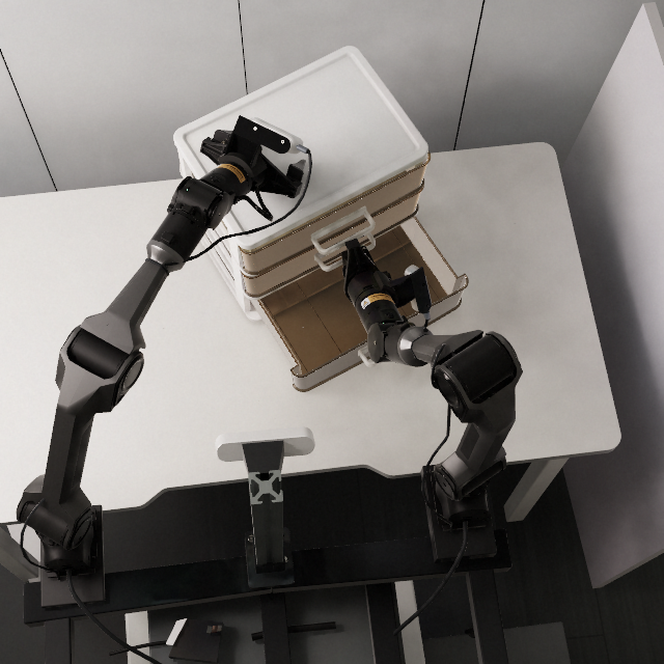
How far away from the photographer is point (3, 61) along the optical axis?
192.6cm

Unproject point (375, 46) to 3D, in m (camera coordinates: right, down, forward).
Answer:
(0.074, -0.493, 1.980)

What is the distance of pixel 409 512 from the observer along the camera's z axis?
2620 mm

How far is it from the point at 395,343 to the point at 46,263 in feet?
2.395

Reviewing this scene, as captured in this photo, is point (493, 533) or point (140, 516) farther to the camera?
point (140, 516)

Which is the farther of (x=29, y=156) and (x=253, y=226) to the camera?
(x=29, y=156)

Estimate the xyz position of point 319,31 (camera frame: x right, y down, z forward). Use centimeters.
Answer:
(-2.2, -50.4, 192.8)

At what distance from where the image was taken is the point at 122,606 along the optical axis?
5.780ft

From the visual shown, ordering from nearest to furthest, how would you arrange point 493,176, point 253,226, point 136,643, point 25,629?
1. point 253,226
2. point 136,643
3. point 493,176
4. point 25,629

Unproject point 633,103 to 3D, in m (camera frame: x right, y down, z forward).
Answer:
(0.518, -0.393, 1.974)

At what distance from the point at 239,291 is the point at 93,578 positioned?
52.0 cm

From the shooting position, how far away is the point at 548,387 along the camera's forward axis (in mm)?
1942

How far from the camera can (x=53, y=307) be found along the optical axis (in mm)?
1984

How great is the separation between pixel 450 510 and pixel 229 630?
1.337 feet

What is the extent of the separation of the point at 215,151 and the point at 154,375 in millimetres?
427

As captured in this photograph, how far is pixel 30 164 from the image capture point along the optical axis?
2223 mm

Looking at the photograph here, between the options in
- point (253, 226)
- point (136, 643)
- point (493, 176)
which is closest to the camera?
point (253, 226)

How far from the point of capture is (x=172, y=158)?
88.67 inches

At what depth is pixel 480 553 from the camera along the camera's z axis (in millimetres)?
1786

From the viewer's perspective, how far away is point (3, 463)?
1877mm

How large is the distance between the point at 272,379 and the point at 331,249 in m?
0.283

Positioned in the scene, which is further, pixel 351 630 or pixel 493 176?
pixel 493 176

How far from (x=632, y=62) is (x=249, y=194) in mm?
714
